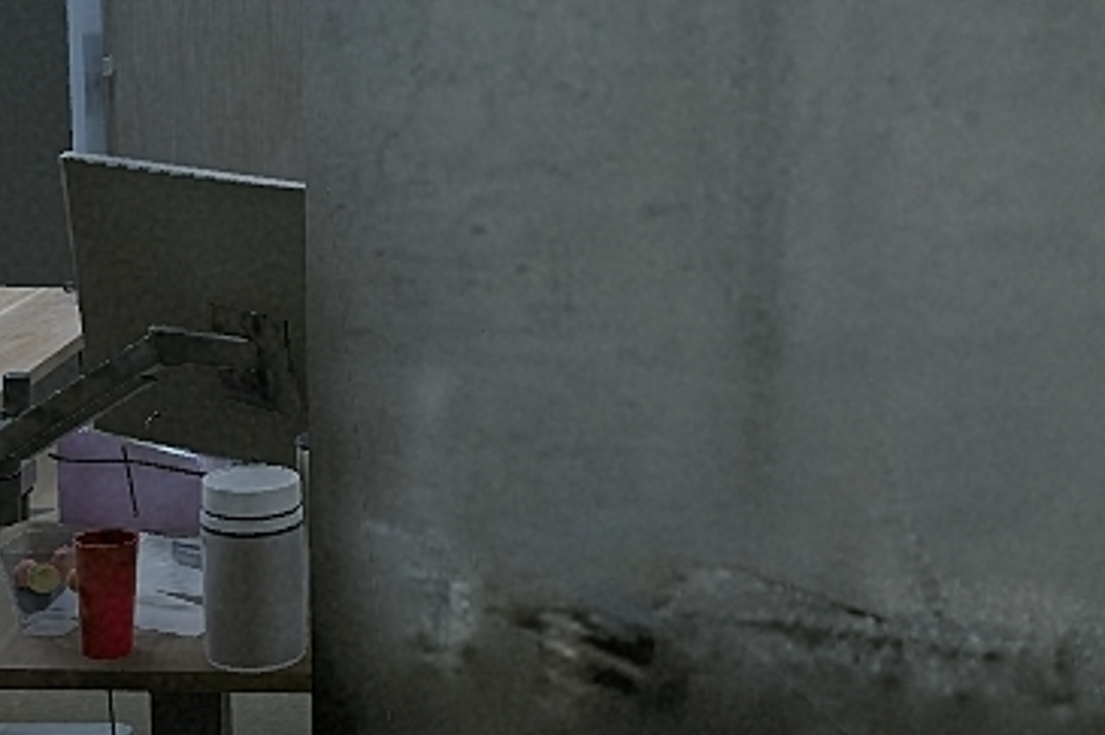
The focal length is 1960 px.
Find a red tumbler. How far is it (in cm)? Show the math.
Pixel: (116, 552)
Opposite edges: (105, 530), (105, 658)
Size in pixels = 658 - 530 = 128 px
Physical size ~ 14.3 cm
Distance from the camera = focal length * physical size / size in pixels = 1960 * 14.3 / 128 = 219.0 cm
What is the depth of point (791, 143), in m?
2.029
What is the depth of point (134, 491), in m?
2.603
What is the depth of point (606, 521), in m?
2.111
